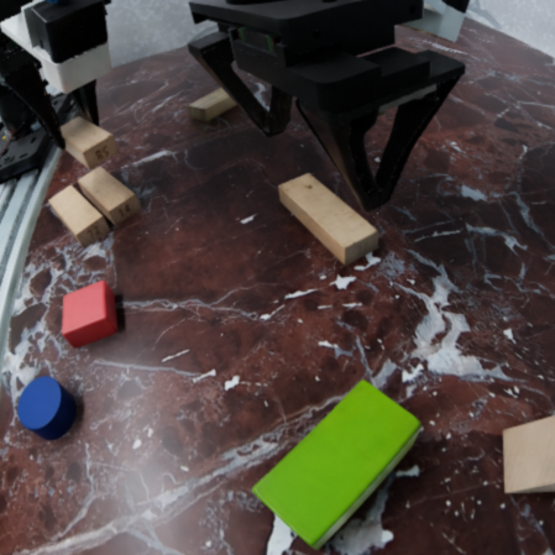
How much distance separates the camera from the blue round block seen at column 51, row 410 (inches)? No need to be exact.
Around 7 inches.
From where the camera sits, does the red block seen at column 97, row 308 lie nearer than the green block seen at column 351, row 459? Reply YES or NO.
NO.
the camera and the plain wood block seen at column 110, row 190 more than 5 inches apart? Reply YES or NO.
YES.
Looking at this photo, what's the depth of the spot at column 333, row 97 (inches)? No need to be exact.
Around 4 inches.
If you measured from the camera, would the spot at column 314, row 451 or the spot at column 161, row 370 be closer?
The spot at column 314, row 451.
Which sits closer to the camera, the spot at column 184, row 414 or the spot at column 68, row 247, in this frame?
The spot at column 184, row 414.
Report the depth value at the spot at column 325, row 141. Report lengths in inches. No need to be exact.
Around 6 inches.
